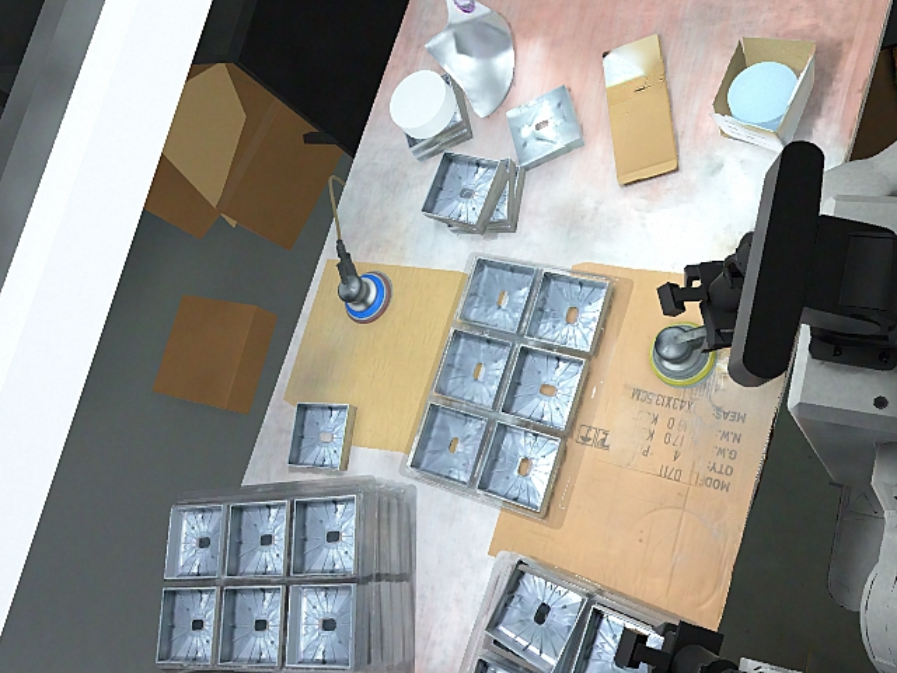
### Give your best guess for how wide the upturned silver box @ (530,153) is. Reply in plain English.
The true width of the upturned silver box @ (530,153) is 0.4 feet.

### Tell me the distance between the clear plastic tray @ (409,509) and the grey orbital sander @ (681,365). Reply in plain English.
The vector from the clear plastic tray @ (409,509) to the grey orbital sander @ (681,365) has a length of 1.9 feet.

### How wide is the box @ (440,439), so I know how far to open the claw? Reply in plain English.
The breadth of the box @ (440,439) is about 0.4 feet.

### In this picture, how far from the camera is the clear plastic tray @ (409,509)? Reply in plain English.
The depth of the clear plastic tray @ (409,509) is 5.2 feet.

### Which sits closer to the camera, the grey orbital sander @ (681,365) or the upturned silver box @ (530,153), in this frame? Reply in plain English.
Of the grey orbital sander @ (681,365) and the upturned silver box @ (530,153), the shallower in depth is the grey orbital sander.

